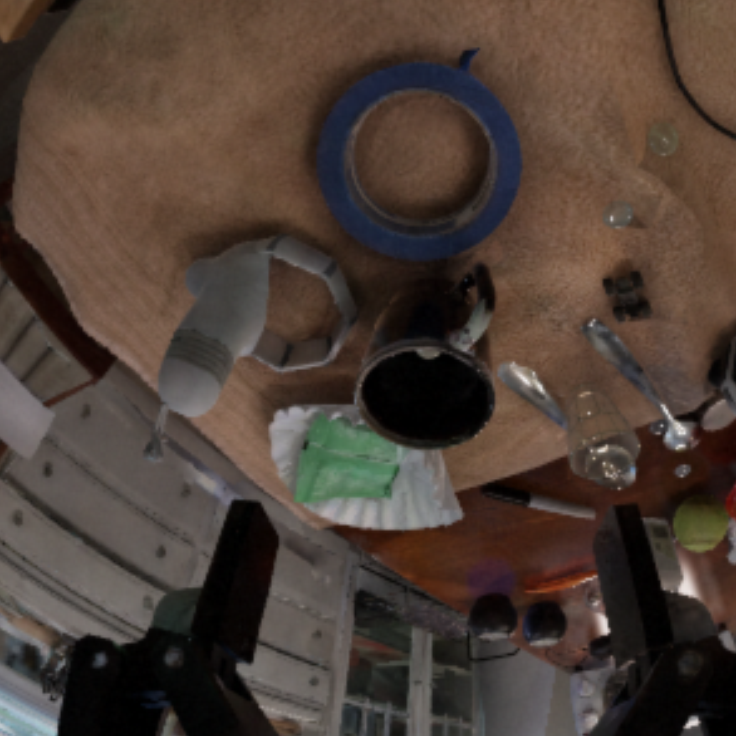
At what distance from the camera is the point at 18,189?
293 millimetres

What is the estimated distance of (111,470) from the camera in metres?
1.399

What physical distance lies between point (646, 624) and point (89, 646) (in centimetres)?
11.7

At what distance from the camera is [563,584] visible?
0.538 metres

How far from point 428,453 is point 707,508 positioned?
0.317 m

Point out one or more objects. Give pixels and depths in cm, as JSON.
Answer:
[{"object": "light grey gadget", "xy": [224, 340], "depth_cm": 23.8}, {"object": "blue tape roll", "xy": [445, 232], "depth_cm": 24.5}]

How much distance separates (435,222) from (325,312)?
9.7 centimetres

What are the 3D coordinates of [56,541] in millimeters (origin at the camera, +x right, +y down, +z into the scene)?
(-888, 495, 1090)

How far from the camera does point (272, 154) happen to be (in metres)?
0.247

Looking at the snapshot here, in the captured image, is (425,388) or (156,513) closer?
(425,388)

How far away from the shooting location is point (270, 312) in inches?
12.94

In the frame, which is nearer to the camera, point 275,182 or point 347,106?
point 347,106

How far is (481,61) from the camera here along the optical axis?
8.05 inches

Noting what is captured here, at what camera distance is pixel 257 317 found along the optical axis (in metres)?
0.258

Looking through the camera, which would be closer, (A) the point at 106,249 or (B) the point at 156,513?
(A) the point at 106,249

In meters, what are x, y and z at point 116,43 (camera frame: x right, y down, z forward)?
(-0.165, -0.189, 0.216)

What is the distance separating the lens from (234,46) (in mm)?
215

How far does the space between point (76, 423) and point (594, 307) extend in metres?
1.567
